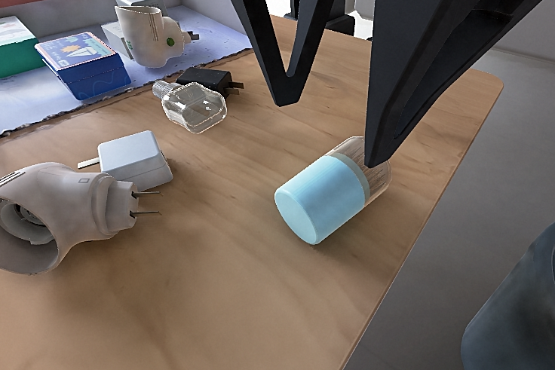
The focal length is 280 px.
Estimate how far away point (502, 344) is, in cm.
34.9
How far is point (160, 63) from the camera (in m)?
0.32
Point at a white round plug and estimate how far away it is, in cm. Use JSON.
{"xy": [151, 49], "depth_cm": 30.2}
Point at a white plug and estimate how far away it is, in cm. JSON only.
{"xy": [35, 214], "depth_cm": 13.9}
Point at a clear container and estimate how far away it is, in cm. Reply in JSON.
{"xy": [299, 206], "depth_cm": 15.2}
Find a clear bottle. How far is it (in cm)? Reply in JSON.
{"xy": [196, 108], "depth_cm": 23.5}
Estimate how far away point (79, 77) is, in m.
0.27
